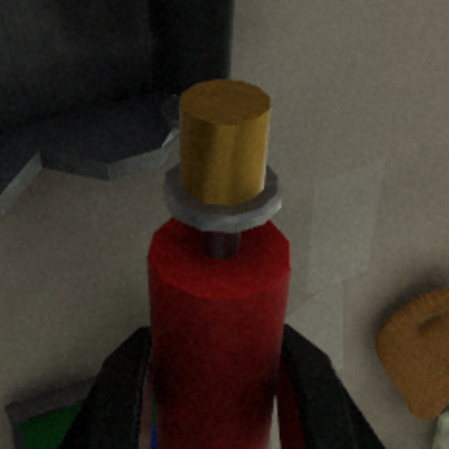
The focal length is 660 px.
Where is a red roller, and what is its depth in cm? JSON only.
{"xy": [212, 369], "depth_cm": 12.1}
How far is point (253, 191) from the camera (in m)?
0.105
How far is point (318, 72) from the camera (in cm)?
28.3
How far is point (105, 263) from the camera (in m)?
0.288
